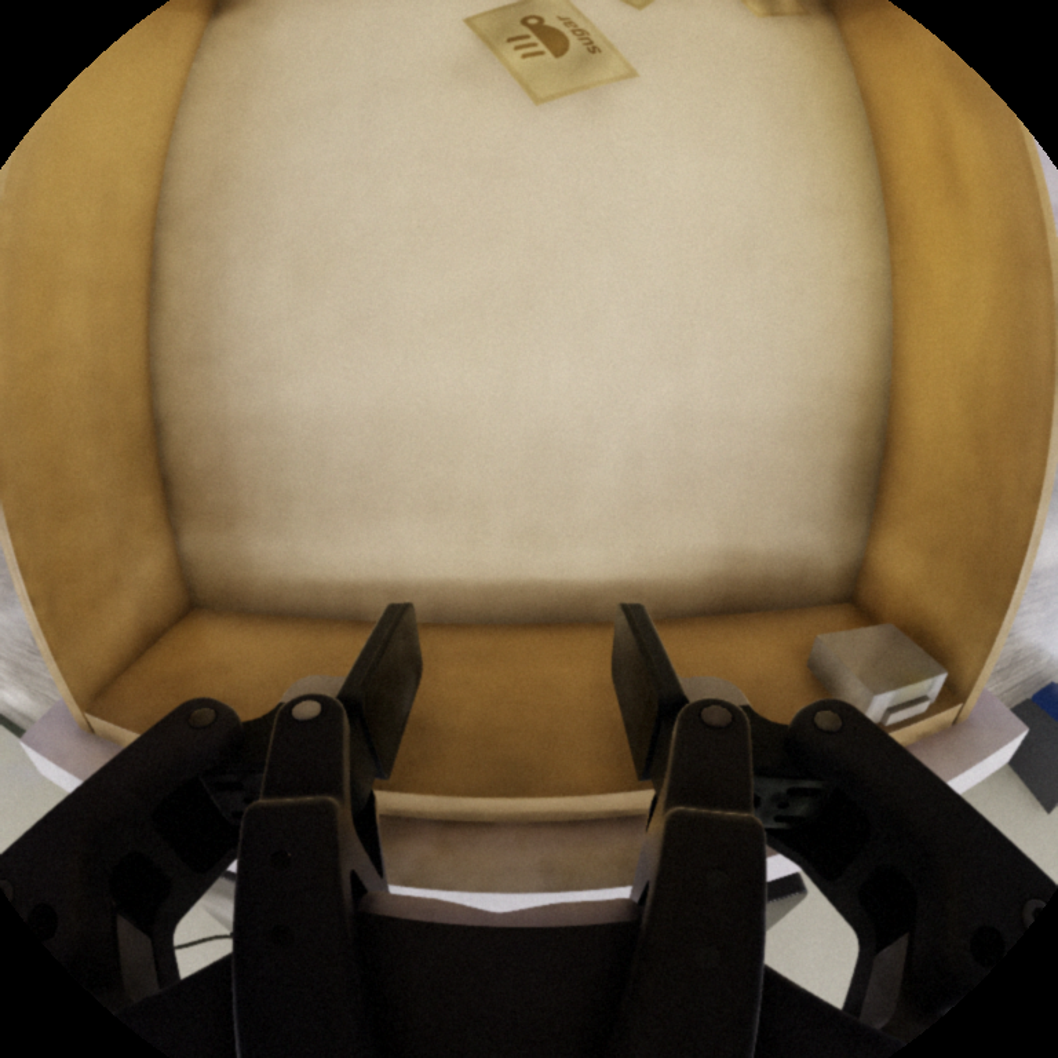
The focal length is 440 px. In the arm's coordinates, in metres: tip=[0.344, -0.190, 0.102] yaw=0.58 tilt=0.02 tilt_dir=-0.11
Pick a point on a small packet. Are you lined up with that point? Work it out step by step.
Small packet: at (531, 32)
Spot straight below the gripper: (517, 556)
Gap right in the picture ~ 0.006 m
Gap up in the picture ~ 0.202 m
Picture right, in the arm's axes = (cos(yaw), sin(yaw)) = (cos(0.58), sin(0.58)) = (0.836, 0.548)
Picture up, in the arm's axes = (-sin(yaw), cos(yaw)) = (-0.548, 0.836)
Move = gap right * picture right + gap up * picture up = 0.006 * (0.836, 0.548) + 0.202 * (-0.548, 0.836) = (-0.106, 0.172) m
Goal = tip + move = (0.344, -0.190) + (-0.106, 0.172) = (0.238, -0.018) m
Length of the move = sqrt((-0.106)**2 + 0.172**2) = 0.202 m
Lined up (within 0.02 m)? 0.202 >= 0.02, so no
